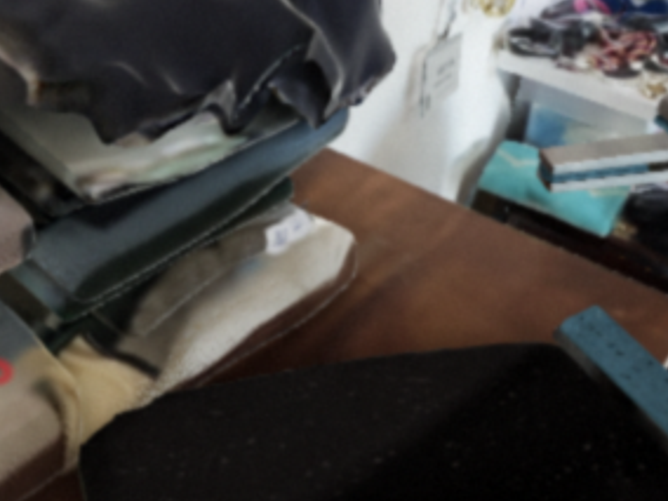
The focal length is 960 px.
> How far do you reckon pixel (170,344) is from the grey-brown folded shirt at (283,226)?
113 millimetres
> The black crumpled clothing at (198,19) or the grey-brown folded shirt at (283,226): which one is farther away from the camera?
the grey-brown folded shirt
> Calculate the distance from pixel (259,118) to the black crumpled clothing at (198,19).
97 millimetres
> What's the 3D distance pixel (177,5) to pixel (8,90)?
84 millimetres
> Tell me: pixel (483,452) or pixel (8,90), which is nearer the camera?
pixel (8,90)
> Give me the range from the camera to pixel (259,118).
506 millimetres
